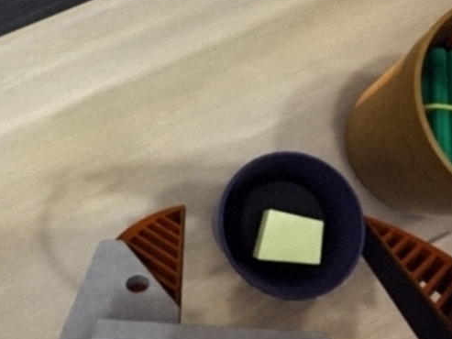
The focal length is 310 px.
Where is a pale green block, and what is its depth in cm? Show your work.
Position in the image: (282, 228)
Edges: (258, 234), (321, 239)
Size in the image = √((321 − 258)² + (239 − 234)²) = 63 px
Real size ≈ 3.2 cm
Distance from the camera = focal length × real size ÷ size in the image = 310 × 3.2 ÷ 63 = 15.7 cm
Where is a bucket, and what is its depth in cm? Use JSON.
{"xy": [397, 124], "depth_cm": 18.6}
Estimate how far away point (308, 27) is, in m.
0.280
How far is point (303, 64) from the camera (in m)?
0.272
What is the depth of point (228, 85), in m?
0.267
